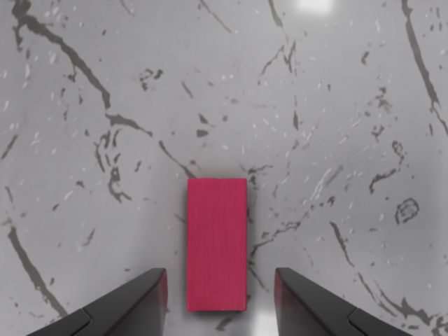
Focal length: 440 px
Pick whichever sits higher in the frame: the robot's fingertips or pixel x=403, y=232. pixel x=403, y=232
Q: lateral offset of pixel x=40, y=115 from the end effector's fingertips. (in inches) 2.4 inches left
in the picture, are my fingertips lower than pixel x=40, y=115 yes
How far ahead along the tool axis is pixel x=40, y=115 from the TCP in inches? about 1.6 inches
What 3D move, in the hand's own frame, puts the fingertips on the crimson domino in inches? 0.0 inches left, 0.0 inches up, 0.8 inches forward
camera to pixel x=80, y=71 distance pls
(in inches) about 6.0 inches
